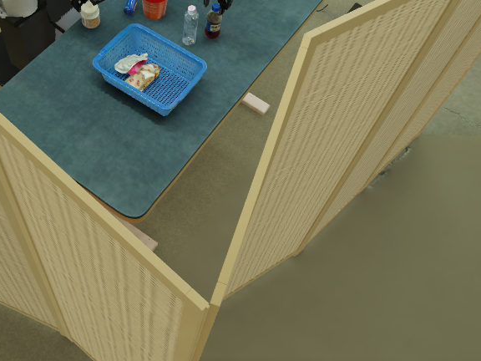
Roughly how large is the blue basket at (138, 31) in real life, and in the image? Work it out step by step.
True span: about 35.9 cm
Edge pixels: (108, 42), (189, 91)
Apparent span = sqrt((189 - 108)^2 + (91 - 42)^2) = 95 px
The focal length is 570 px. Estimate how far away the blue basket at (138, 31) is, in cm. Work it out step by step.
Distance from the camera = focal length * true span / apparent span = 570 * 35.9 / 95 = 215.4 cm
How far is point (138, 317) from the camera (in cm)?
115.5
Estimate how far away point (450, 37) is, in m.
1.663
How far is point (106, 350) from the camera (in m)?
1.868
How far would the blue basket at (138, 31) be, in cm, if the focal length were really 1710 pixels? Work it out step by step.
Distance from the camera = focal length * true span / apparent span = 1710 * 35.9 / 95 = 646.2 cm
